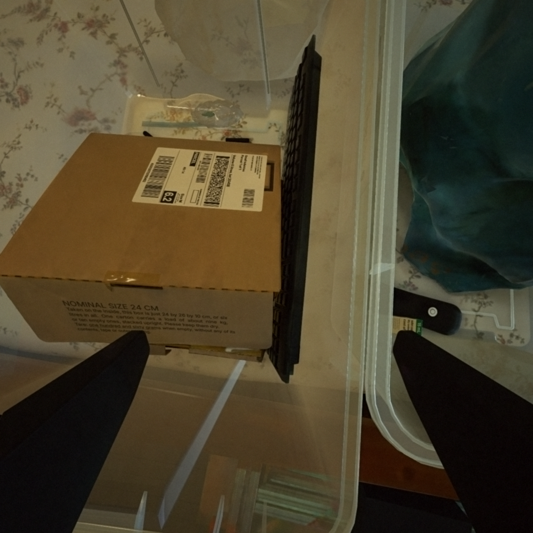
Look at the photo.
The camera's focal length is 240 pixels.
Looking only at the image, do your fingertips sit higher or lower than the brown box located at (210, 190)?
lower
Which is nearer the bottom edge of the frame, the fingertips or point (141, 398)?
point (141, 398)
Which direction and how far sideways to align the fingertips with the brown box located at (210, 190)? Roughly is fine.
left by 0.07m
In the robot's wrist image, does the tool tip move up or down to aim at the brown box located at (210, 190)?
up
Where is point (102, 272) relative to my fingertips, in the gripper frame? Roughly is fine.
left by 0.16m, down by 0.05m, forward by 0.14m
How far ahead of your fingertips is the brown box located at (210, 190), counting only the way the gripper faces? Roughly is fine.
0.24m
